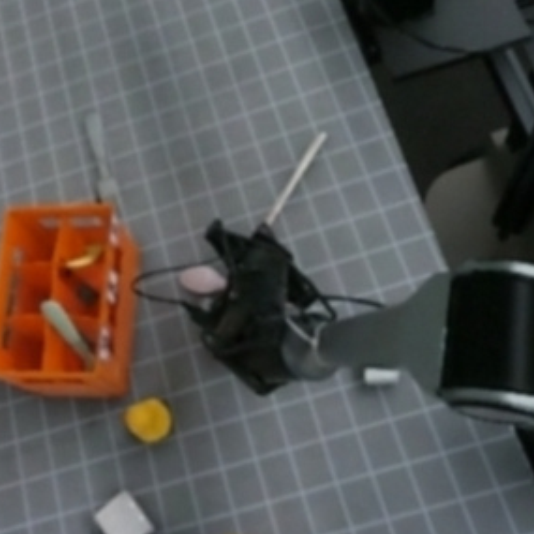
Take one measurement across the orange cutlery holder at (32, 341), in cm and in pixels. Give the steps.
Real size ≈ 22.0 cm
Edges: (52, 394), (68, 206)
Size in pixels = sqrt((68 - 52)^2 + (394 - 206)^2) = 189 px
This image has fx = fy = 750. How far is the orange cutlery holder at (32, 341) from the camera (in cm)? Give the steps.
Distance from the camera = focal length * real size / size in pixels = 750 * 22.0 / 189 = 87.3 cm
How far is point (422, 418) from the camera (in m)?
0.813
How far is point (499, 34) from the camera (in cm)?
97.6
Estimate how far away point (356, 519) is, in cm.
79.0
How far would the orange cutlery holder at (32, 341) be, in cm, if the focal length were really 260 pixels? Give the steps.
Distance from the camera = focal length * real size / size in pixels = 260 * 22.0 / 189 = 30.3 cm
